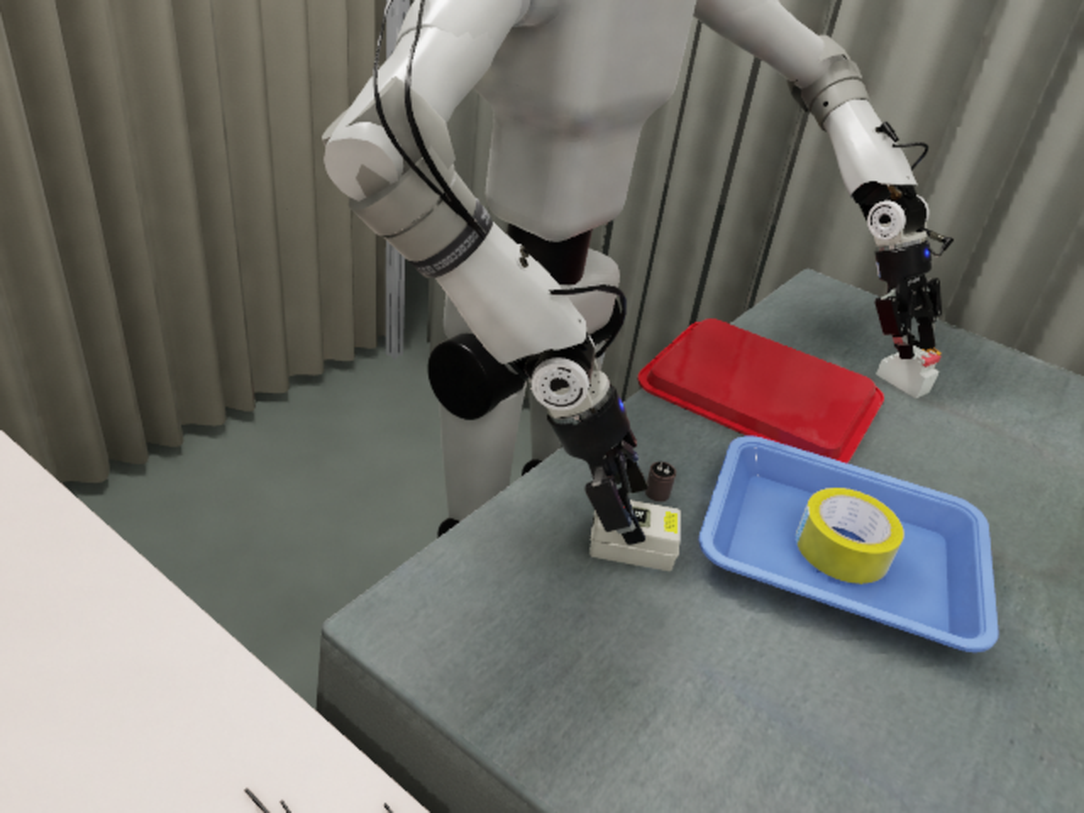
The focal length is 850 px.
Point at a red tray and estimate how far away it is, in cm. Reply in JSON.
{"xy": [773, 373], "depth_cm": 127.7}
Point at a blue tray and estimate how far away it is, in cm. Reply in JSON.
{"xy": [741, 539], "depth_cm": 100.6}
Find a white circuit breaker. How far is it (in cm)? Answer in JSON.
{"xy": [915, 380], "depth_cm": 130.5}
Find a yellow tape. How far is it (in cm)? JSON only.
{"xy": [842, 505], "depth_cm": 101.9}
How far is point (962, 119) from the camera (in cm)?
144.8
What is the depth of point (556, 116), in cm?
101.6
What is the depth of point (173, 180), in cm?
179.9
